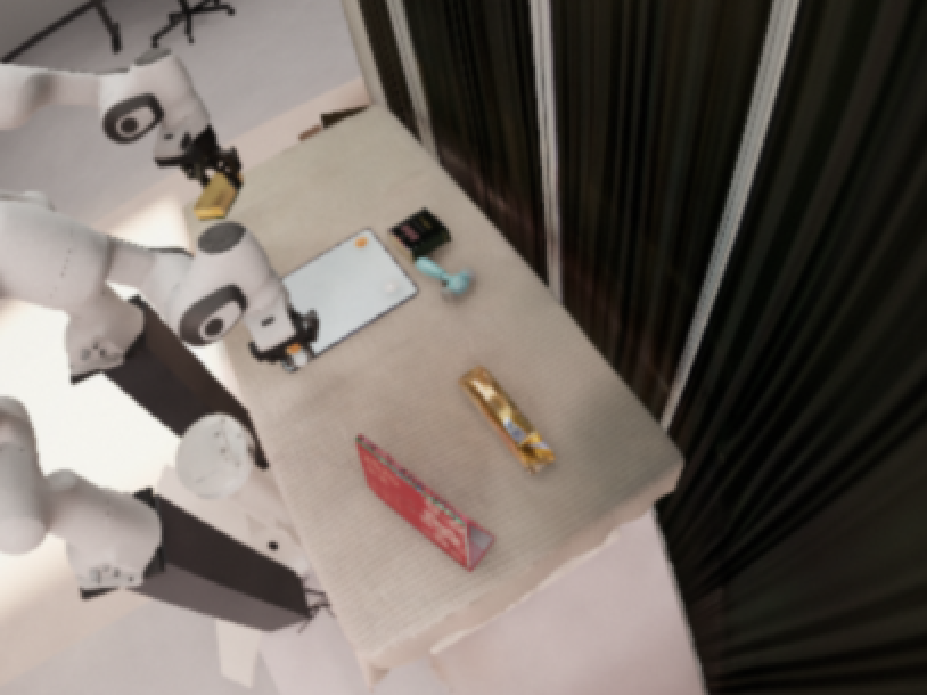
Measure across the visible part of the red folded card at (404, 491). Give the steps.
Real span ≈ 24.0 cm
Edges: (360, 456), (483, 555)
Apparent span = sqrt((483 - 360)^2 + (555 - 456)^2) = 158 px
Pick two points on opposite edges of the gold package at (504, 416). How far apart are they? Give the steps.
Real span ≈ 20.6 cm
Edges: (470, 371), (543, 466)
Apparent span = sqrt((543 - 470)^2 + (466 - 371)^2) = 120 px
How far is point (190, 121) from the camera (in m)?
0.921
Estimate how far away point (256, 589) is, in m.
1.286
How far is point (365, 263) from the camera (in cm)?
121.6
